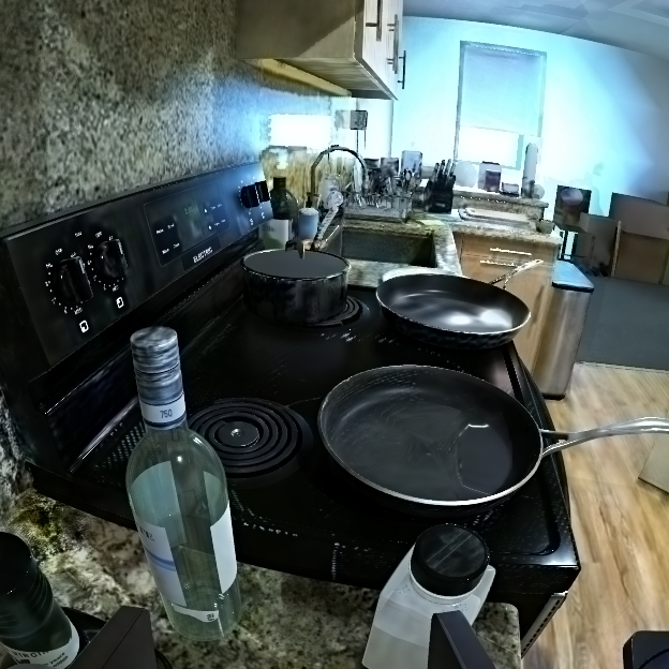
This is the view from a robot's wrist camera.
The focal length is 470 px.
<question>Looking at this photo, would you say the black pot at [286, 297] is nearer to the camera than the spot at [150, 636]? Return JSON.</question>
<answer>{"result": false}</answer>
<question>Which is the more faraway one, the black frying pan at [449, 323] or the clear glass bottle at [175, 473]? Return JSON.</question>
<answer>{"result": "black frying pan"}</answer>
<question>Please estimate how far the clear glass bottle at [175, 473] lies from the black pot at [286, 297]. Answer in centimeters. Return JSON.</question>
<answer>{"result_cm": 58.1}</answer>
<question>Estimate the distance from the camera to the spot at [48, 588]. Answer in centimeters. Return JSON.</question>
<answer>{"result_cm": 12.8}</answer>
<question>What margin of depth does the spot at [298, 314] have over the spot at [6, 210], in centimeters? Return JSON.</question>
<answer>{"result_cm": 43.7}</answer>
